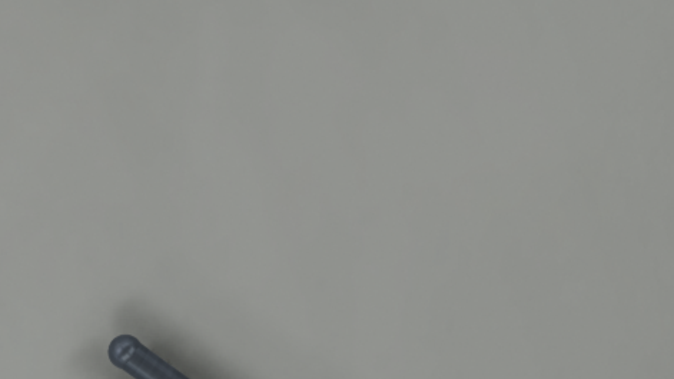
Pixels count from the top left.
Operator: Guess how far the spot at pixel <467, 376> is from the lens. In centimetres, please.
Robot: approx. 22.8 centimeters
Operator: Report the point-to-point distance between the spot at pixel <541, 319> and the spot at pixel <118, 285>. In centimetres, please.
Robot: approx. 5.5 centimeters
Operator: Give me the depth of the spot at pixel <587, 295>. In centimetres, please.
Robot: approx. 23.0 centimeters
Operator: Measure the straight-line distance from the spot at pixel <467, 376> to the spot at pixel <587, 295>. In centimetres, please.
Robot: approx. 1.9 centimeters
